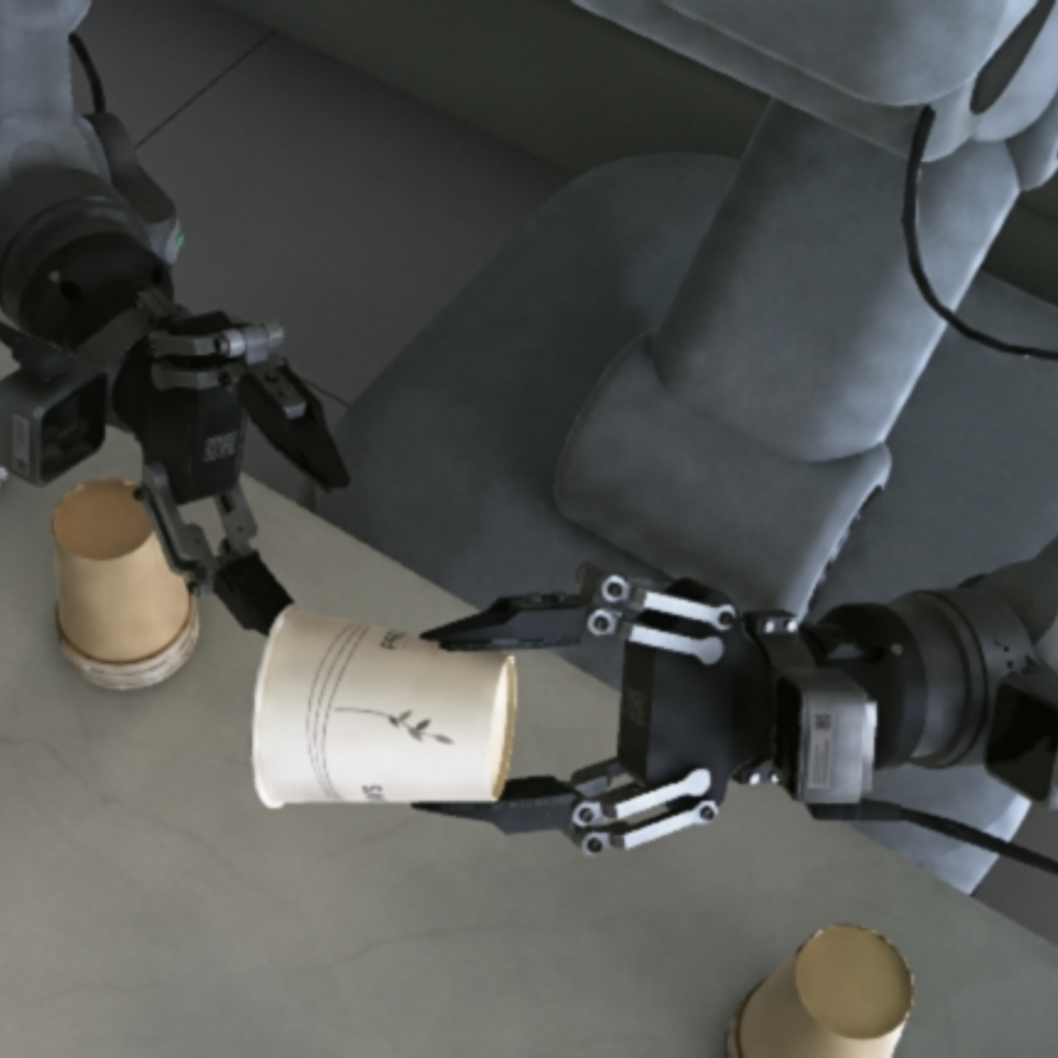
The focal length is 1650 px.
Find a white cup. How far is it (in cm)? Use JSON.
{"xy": [422, 743], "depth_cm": 56.8}
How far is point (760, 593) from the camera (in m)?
1.098
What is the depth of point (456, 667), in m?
0.577
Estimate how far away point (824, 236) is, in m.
1.063
